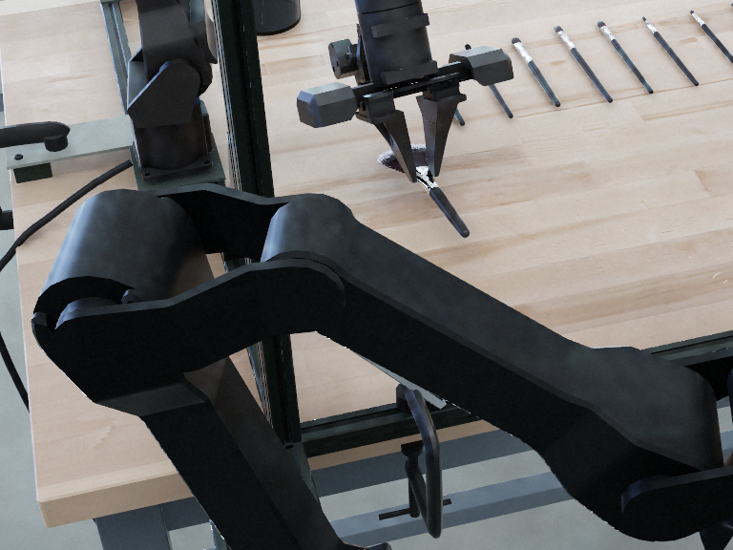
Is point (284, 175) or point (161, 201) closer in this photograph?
point (161, 201)

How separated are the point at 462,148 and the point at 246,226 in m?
0.741

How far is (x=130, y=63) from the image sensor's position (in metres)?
1.256

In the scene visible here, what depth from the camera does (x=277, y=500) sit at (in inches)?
25.71

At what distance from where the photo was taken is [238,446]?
2.055ft

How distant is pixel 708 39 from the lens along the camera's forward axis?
1454 millimetres

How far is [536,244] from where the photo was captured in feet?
3.946

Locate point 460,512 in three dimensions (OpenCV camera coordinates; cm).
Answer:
(11.7, 29.6, 172.4)

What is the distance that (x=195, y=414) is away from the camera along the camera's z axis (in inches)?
24.13

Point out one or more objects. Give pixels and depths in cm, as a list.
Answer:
- fan makeup brush (440, 199): 120.6 cm

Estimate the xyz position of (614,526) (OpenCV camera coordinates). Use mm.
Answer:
(111, 112, 614)

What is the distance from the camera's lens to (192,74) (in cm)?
118.6

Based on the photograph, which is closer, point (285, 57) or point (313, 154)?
point (313, 154)

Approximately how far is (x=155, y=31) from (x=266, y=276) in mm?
669

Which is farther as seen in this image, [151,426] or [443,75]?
[443,75]

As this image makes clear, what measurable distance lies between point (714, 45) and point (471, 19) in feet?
0.856

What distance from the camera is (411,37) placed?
1182 mm

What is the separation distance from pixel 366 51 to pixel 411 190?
0.144 m
